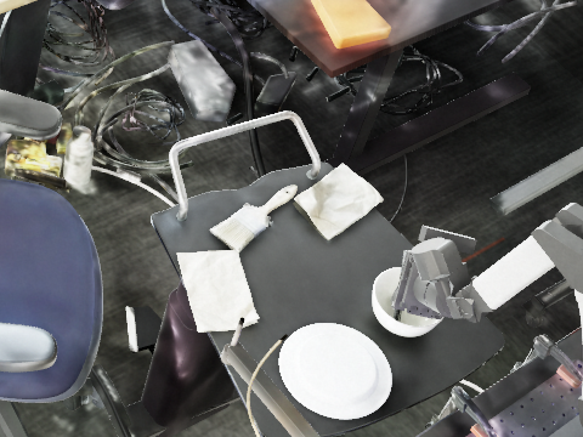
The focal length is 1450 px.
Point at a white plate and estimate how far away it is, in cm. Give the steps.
Pixel: (345, 386)
Endpoints: (283, 344), (387, 396)
Size in pixels = √((387 - 283)² + (396 - 344)²) = 116 px
Physical size ≈ 19.2 cm
Distance = focal length · physical size / size in pixels = 1450 · 19.2 / 116 = 240.0 cm
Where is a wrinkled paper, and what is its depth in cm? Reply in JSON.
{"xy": [210, 272], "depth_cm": 244.8}
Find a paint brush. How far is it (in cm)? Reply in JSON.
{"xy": [253, 226], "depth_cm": 253.5}
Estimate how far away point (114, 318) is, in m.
3.209
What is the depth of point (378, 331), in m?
2.470
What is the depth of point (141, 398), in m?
2.973
